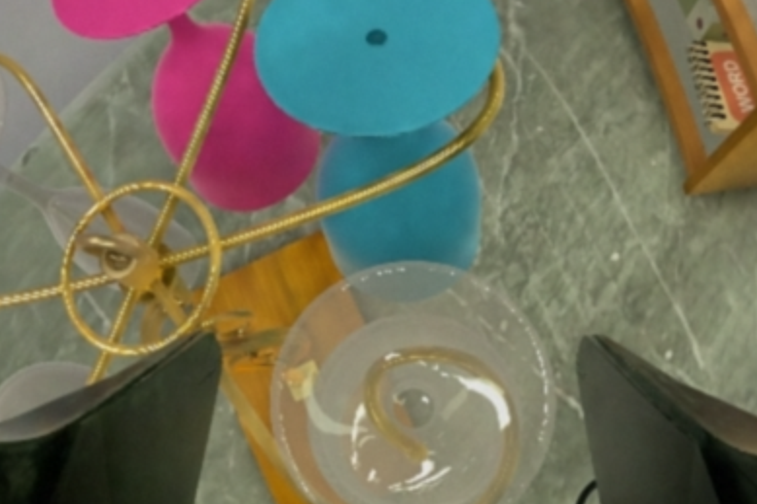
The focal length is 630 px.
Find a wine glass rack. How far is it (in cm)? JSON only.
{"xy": [248, 292], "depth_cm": 48.8}
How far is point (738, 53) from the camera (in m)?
0.39
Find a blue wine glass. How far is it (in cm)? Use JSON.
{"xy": [409, 22], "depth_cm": 18.2}
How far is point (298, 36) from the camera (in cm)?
18.1
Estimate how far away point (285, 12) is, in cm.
18.3
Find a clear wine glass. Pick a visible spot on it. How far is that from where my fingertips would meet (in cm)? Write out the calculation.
Where the fingertips would meet: at (398, 325), depth ≈ 14.2 cm
Clear wine glass: at (392, 446), depth ≈ 14.8 cm
Ahead = object depth - fingertip depth = 14.8 - 14.2 = 0.6 cm
Right of the fingertips ≈ -0.2 cm
Down from the fingertips ≈ 2.9 cm
Total distance = sqrt(ahead^2 + right^2 + down^2) = sqrt(0.6^2 + (-0.2)^2 + 2.9^2) = 3.0 cm
